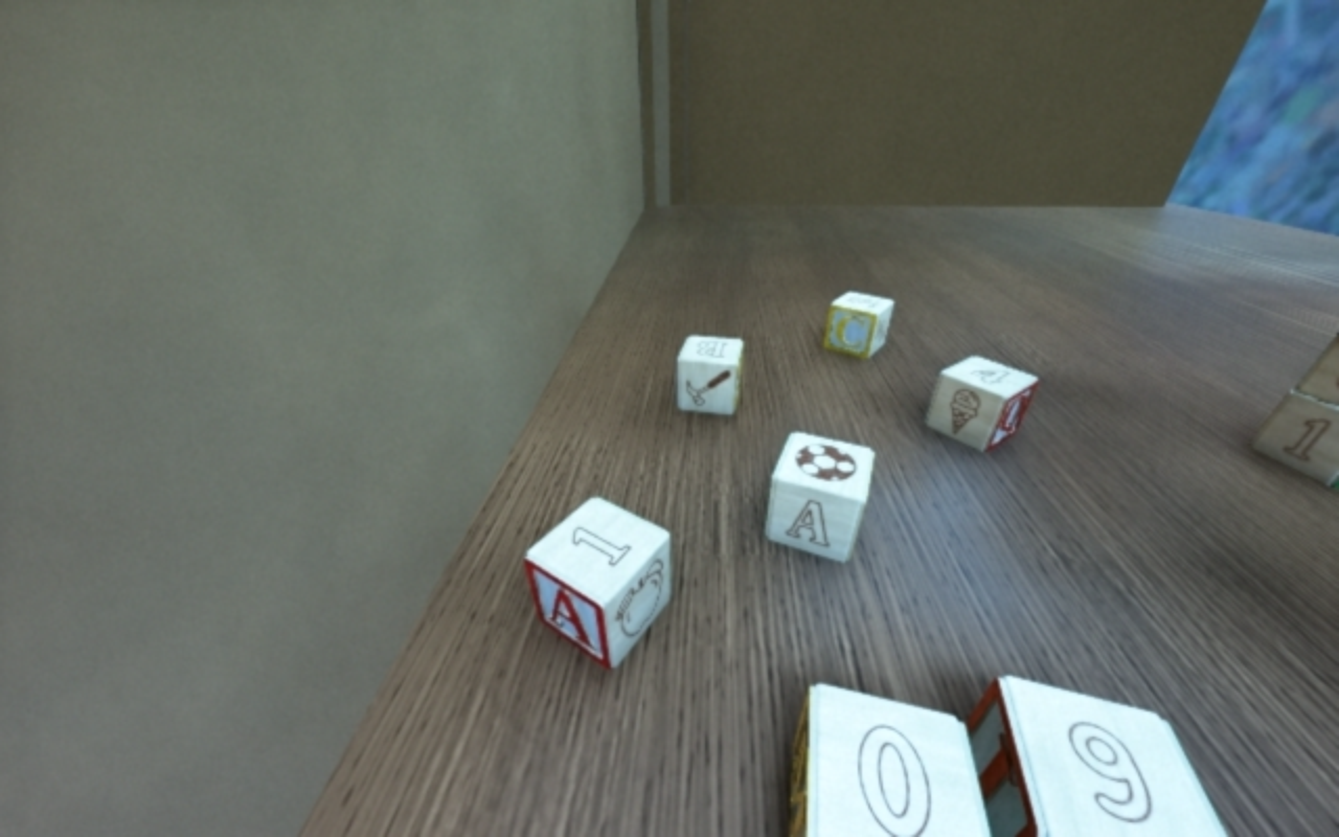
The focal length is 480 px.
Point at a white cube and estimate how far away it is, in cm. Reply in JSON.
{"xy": [808, 519], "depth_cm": 16.2}
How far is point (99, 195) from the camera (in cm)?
6.8
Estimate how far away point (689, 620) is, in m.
0.15
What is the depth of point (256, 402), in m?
0.09
